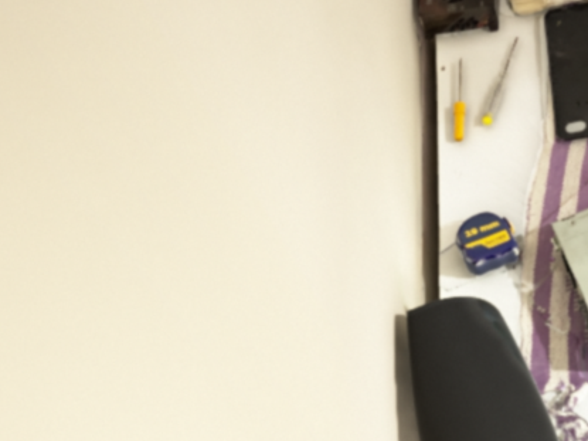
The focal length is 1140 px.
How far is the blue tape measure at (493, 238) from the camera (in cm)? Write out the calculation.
Actual span ≈ 6.6 cm
Edge pixels: (459, 251), (514, 231)
Apparent span = √((514 − 459)² + (251 − 231)²) = 59 px
Depth = focal length × actual span / apparent span = 1140 × 6.6 / 59 = 127.5 cm
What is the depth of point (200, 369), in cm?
66.4
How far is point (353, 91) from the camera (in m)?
1.097
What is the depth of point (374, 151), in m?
1.154
